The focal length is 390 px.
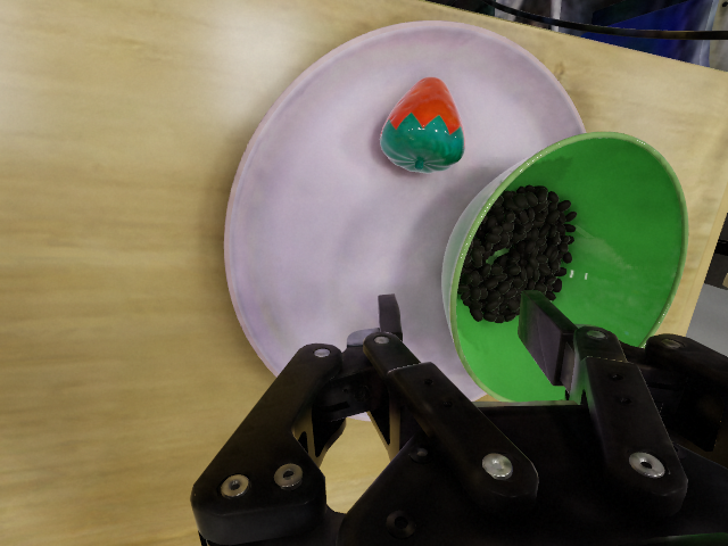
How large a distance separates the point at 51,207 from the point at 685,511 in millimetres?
256

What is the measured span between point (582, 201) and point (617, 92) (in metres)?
0.09

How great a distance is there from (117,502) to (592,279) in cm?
34.9

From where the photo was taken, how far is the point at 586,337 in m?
0.12

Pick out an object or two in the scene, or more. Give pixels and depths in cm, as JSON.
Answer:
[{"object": "strawberry", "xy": [420, 143], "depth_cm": 19.8}]

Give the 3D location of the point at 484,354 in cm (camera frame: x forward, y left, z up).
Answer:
(25.6, -7.8, -5.3)

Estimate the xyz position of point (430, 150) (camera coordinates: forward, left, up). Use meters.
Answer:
(0.201, -0.034, 0.062)

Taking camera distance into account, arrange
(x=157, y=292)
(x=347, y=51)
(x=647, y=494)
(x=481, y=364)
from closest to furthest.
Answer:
(x=647, y=494)
(x=347, y=51)
(x=157, y=292)
(x=481, y=364)

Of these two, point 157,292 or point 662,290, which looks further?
point 662,290

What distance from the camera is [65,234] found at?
20.1 centimetres

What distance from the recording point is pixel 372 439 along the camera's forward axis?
30.0cm

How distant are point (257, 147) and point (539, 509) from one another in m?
0.18

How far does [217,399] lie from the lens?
0.827ft

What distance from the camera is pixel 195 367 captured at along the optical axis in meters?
0.24

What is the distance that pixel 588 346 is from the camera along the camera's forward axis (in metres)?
0.11

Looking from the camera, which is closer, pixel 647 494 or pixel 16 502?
pixel 647 494

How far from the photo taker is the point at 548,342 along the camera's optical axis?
0.14 meters

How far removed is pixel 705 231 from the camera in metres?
0.35
